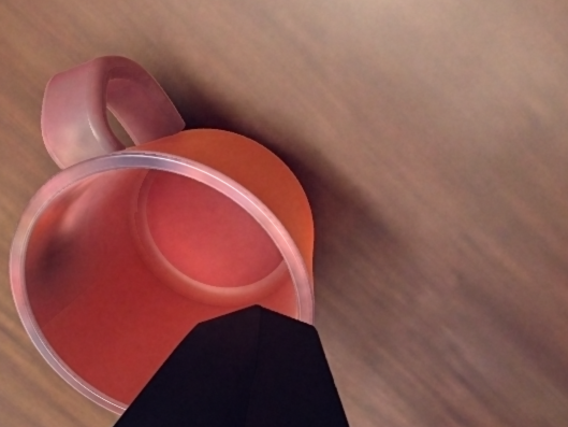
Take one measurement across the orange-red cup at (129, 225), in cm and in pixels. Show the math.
True span ≈ 5.8 cm
Edges: (9, 281), (277, 157)
Span in pixels = sqrt((277 - 9)^2 + (281 - 157)^2) = 295 px
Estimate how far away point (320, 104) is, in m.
0.144
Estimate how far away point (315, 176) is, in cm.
15.1
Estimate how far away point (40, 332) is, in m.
0.125
